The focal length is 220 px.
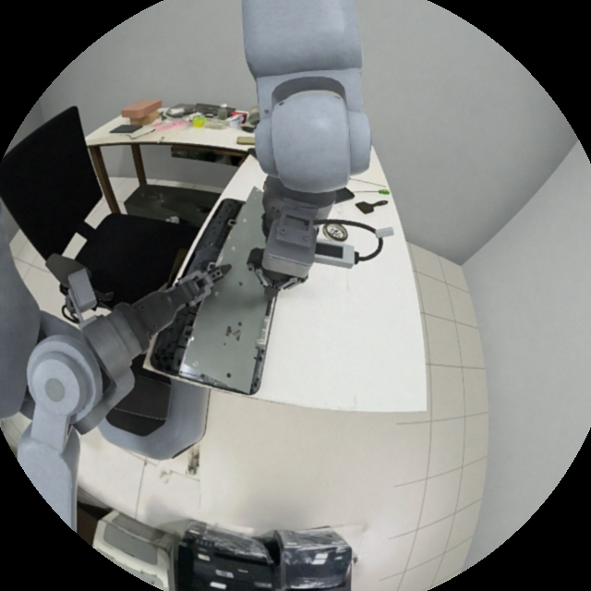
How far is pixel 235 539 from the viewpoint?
527 millimetres

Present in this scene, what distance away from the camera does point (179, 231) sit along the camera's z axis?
31.22 inches

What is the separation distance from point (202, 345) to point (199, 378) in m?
0.069

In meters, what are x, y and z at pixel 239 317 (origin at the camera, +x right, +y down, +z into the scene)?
(-0.094, 0.037, 0.367)

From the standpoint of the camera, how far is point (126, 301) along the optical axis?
1.996ft

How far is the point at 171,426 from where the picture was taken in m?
0.599

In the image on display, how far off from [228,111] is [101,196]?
2.648 feet

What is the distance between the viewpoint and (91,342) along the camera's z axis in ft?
0.504

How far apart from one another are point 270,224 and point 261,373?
0.241m

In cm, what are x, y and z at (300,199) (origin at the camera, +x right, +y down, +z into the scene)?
(0.5, -9.2, 19.9)

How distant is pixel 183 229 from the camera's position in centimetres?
80.1

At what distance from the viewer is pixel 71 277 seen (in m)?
0.150

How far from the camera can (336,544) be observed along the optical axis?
20.29 inches

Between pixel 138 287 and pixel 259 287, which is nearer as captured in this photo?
pixel 259 287

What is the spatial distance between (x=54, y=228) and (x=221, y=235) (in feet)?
2.453

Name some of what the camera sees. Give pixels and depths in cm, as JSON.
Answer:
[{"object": "black keyboard casing", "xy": [173, 342], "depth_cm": 34.4}, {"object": "salmon pink slab", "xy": [154, 104], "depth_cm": 72.4}]

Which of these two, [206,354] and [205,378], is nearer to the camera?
[206,354]

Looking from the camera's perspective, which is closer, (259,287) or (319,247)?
(319,247)
